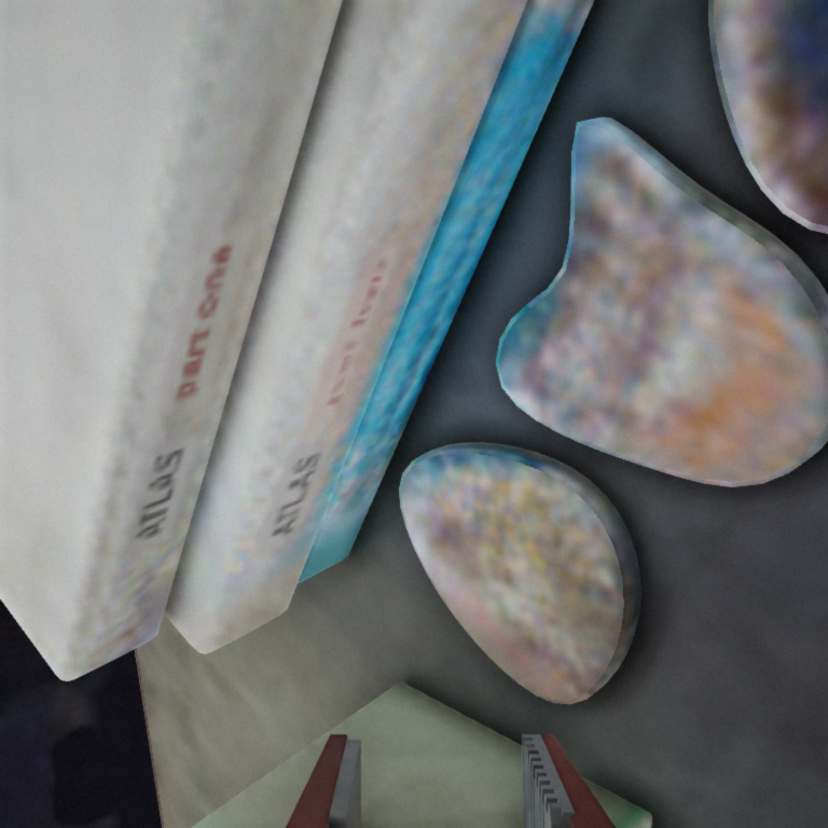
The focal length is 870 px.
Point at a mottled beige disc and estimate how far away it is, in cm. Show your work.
Pixel: (487, 519)
Edges: (447, 445), (616, 671)
Apparent size = √((616 − 447)² + (671 − 445)²) = 282 px
Actual size ≈ 6.2 cm
Distance from the camera = focal length × actual size / apparent size = 870 × 6.2 / 282 = 19.1 cm
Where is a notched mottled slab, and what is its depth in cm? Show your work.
Pixel: (701, 298)
Edges: (637, 463), (729, 205)
Apparent size = √((729 − 637)² + (463 − 205)²) = 274 px
Actual size ≈ 5.2 cm
Distance from the camera = focal length × actual size / apparent size = 870 × 5.2 / 274 = 16.5 cm
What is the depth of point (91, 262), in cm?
14.9
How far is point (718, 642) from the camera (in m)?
0.177
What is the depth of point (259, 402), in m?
0.172
